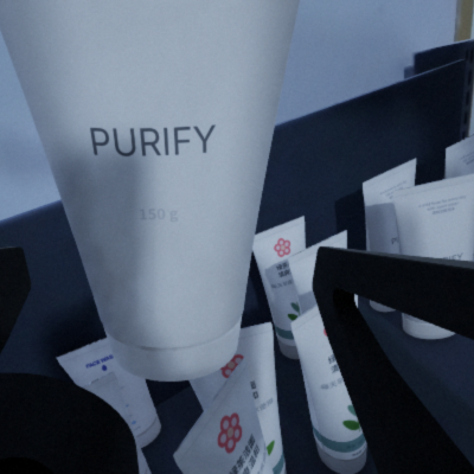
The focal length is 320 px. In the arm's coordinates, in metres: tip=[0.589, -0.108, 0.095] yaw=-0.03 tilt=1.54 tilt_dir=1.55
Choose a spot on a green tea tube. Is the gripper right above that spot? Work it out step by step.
Green tea tube: pixel (207, 441)
Where the gripper would land: (196, 342)
Error right in the image ≈ -0.011 m (measured in the arm's xy plane; from this camera angle, the point appears right of the landing spot)
Error up in the image ≈ 0.010 m (measured in the arm's xy plane; from this camera angle, the point appears below the landing spot)
Image right, in the arm's axes = (cos(yaw), sin(yaw)) = (cos(-0.03), sin(-0.03)) = (1.000, -0.030)
Image up, in the arm's axes = (-sin(yaw), cos(yaw)) = (0.030, 1.000)
Move = error right · image right + error up · image up = -0.011 · (1.000, -0.030) + 0.010 · (0.030, 1.000) = (-0.011, 0.010) m
Goal = tip + move = (0.589, -0.108) + (-0.011, 0.010) = (0.578, -0.098) m
Length of the move = √((-0.011)² + 0.010²) = 0.015 m
Lined up (within 0.02 m)? 0.015 < 0.02, so yes
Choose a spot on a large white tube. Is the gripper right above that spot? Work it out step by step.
Large white tube: pixel (437, 216)
Where the gripper would land: (196, 342)
Error right in the image ≈ 0.199 m
Error up in the image ≈ 0.178 m
Image right, in the arm's axes = (cos(yaw), sin(yaw)) = (cos(-0.03), sin(-0.03)) = (1.000, -0.030)
Image up, in the arm's axes = (-sin(yaw), cos(yaw)) = (0.030, 1.000)
Move = error right · image right + error up · image up = 0.199 · (1.000, -0.030) + 0.178 · (0.030, 1.000) = (0.204, 0.172) m
Goal = tip + move = (0.589, -0.108) + (0.204, 0.172) = (0.793, 0.064) m
Length of the move = √(0.204² + 0.172²) = 0.267 m
Lined up (within 0.02 m)? 0.267 ≥ 0.02, so no
